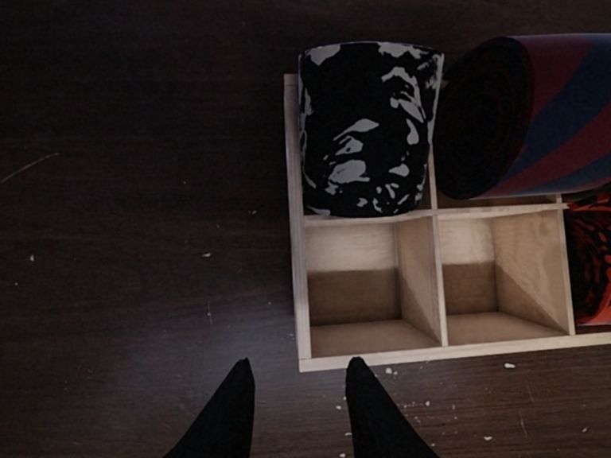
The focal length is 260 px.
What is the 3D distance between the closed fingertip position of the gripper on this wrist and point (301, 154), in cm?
10.2

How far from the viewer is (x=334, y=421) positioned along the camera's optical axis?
0.211 meters

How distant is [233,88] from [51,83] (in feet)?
0.412

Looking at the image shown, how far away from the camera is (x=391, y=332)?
6.55 inches

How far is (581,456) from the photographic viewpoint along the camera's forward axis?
230 millimetres

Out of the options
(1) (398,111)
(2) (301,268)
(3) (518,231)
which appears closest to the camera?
(1) (398,111)

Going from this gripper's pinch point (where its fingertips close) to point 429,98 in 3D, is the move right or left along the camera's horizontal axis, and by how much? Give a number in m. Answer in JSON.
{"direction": "right", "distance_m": 0.059}

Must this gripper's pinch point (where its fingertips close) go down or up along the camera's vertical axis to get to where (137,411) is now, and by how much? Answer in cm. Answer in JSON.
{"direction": "down", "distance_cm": 8.8}

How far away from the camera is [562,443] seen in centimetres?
22.8

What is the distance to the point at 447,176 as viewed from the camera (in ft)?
0.527

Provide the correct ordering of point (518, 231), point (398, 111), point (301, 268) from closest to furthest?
1. point (398, 111)
2. point (301, 268)
3. point (518, 231)

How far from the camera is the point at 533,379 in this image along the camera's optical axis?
0.731ft

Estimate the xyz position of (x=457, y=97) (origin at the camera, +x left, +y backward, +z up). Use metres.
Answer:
(-0.087, -0.150, 0.075)

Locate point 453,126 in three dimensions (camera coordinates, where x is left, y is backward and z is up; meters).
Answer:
(-0.088, -0.155, 0.061)

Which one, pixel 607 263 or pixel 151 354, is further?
pixel 151 354

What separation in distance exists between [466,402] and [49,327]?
1.087 feet

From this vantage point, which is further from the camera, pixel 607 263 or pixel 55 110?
pixel 55 110

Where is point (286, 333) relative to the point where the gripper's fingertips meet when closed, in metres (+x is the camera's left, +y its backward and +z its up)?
(0.014, -0.112, -0.031)

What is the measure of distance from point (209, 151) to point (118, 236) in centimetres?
9.1

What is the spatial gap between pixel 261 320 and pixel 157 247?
0.096 metres

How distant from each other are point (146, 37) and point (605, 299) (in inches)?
12.62

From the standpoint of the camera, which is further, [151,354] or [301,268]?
[151,354]

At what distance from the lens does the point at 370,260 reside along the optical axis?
19.2 cm

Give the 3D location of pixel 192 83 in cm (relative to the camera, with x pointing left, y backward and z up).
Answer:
(8.3, -19.1, 10.6)

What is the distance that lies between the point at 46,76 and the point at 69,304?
163mm

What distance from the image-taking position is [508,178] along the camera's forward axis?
0.115 m

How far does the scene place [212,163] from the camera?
194 mm
